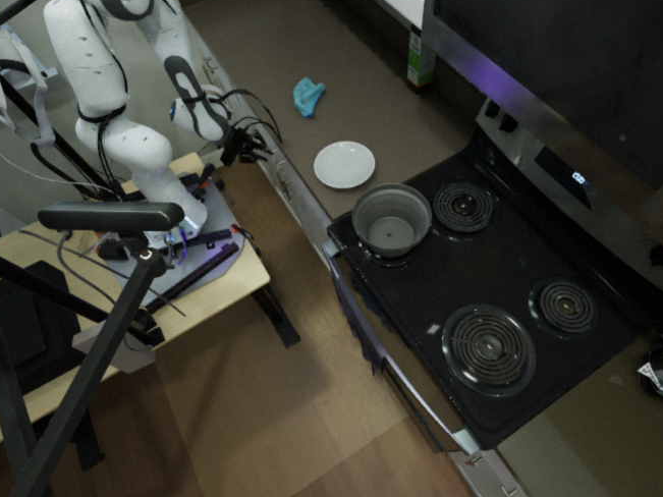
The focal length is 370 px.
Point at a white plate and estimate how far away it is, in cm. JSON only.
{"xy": [340, 155], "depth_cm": 125.3}
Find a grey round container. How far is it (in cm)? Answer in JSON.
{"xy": [384, 213], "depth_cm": 111.7}
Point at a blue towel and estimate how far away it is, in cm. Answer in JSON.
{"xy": [306, 101], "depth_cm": 136.1}
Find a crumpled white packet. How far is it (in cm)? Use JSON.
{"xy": [662, 385], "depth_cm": 86.0}
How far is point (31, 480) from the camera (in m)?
0.423
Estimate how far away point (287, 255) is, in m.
2.156
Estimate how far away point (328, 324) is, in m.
1.961
